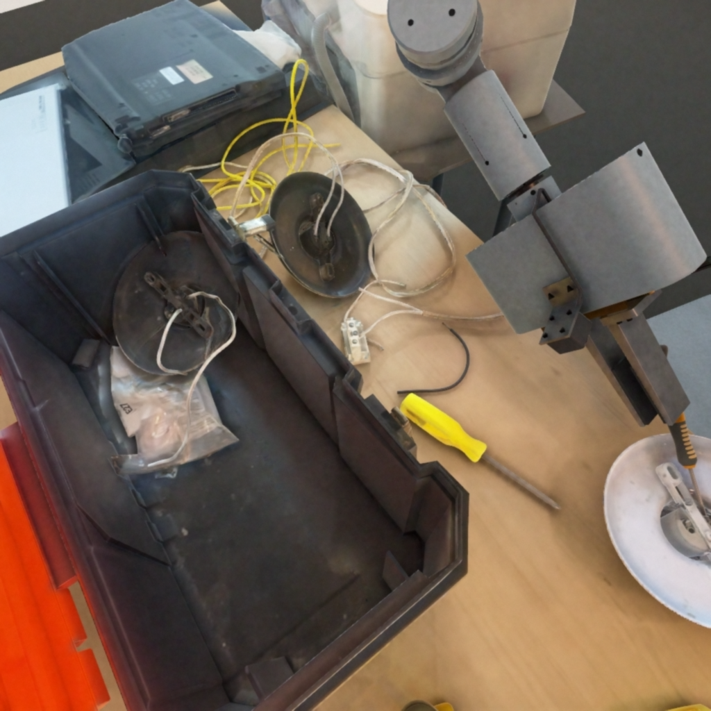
Which is closer to the camera if you compare the white cable near (361, 160) and the yellow screwdriver near (440, 425)? Answer in JSON.
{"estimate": "yellow screwdriver"}
Which is closer to the camera if you compare the dark grey laptop near (182, 68) and the dark ceiling light fitting near (336, 263)? Answer in JSON.
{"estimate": "dark ceiling light fitting"}
Which is closer to the camera if you compare the yellow cable near (237, 177) and the surface at (256, 407)? Answer in JSON.
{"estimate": "surface at (256, 407)"}
Which is closer to the camera if you compare the surface at (77, 428) and the black light fitting near (170, 334)? Answer in JSON.
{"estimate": "surface at (77, 428)"}
Which is closer to the camera if you compare the surface at (454, 257) and the surface at (557, 204)? Answer in JSON.
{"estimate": "surface at (557, 204)"}
